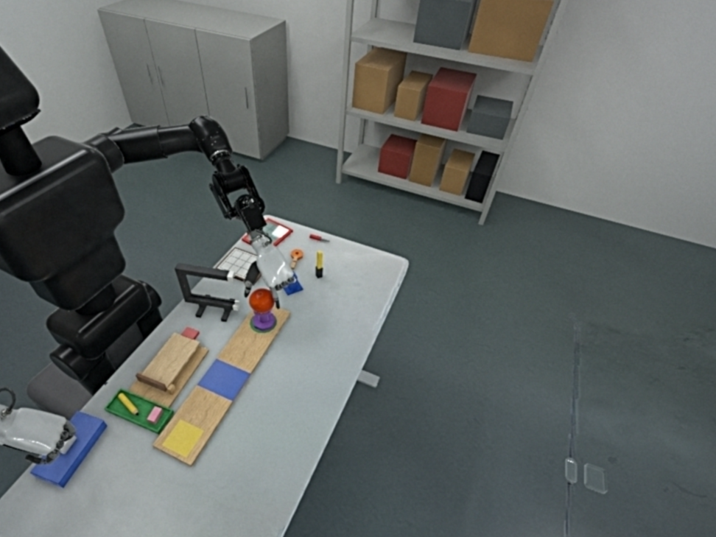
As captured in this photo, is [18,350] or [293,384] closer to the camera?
[293,384]

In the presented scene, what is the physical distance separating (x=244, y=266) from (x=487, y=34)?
1735 mm

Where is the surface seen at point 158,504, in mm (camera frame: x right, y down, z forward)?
(-438, 517, 898)

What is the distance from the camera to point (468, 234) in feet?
8.95

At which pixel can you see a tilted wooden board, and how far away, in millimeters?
(142, 394), 1061 millimeters

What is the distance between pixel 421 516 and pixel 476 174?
190.2cm

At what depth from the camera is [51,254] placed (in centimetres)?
95.5

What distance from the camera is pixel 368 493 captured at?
159.8cm

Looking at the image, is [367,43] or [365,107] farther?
[365,107]

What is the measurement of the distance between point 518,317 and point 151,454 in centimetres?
186.4

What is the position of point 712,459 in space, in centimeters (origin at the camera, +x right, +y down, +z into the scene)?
(142.9, 77.4, 184.1)

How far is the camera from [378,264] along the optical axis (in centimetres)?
149.0

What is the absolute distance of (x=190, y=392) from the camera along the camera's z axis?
1.09m

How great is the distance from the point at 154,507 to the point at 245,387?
33.1 cm

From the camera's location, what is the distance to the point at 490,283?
244.2cm

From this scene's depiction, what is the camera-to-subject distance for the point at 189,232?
8.277ft

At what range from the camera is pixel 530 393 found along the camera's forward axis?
1970 mm

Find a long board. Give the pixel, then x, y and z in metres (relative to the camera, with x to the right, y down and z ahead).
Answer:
[183,440], at (-0.419, 0.411, 0.990)

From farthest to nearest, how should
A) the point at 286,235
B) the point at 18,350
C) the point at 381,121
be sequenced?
1. the point at 381,121
2. the point at 18,350
3. the point at 286,235
